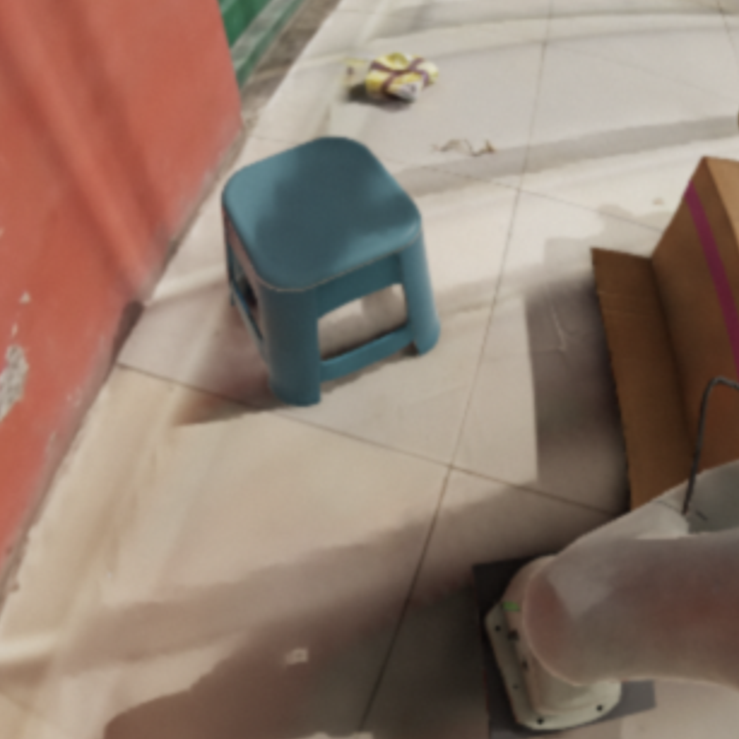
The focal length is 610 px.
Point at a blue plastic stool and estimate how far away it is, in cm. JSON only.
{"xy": [326, 241], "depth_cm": 77.5}
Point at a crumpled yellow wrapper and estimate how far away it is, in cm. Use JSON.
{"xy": [393, 73], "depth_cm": 125.1}
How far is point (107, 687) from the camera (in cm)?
80.7
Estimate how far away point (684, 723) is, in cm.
66.3
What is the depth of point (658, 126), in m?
1.170
